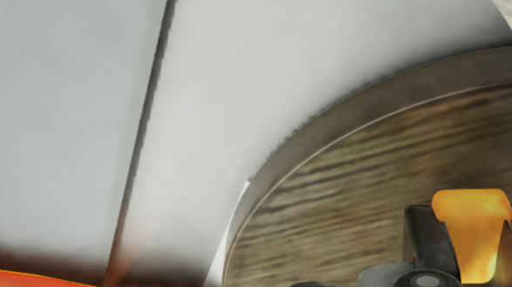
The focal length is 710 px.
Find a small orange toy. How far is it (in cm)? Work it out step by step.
Pixel: (470, 220)
Edge pixels: (464, 189), (495, 267)
Apparent size = sqrt((495 - 464)^2 + (267 - 189)^2) = 84 px
Physical size ≈ 1.9 cm
Distance = focal length * physical size / apparent size = 710 * 1.9 / 84 = 16.1 cm
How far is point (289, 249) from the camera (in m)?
0.197
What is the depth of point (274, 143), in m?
0.189
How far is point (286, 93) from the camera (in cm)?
17.7
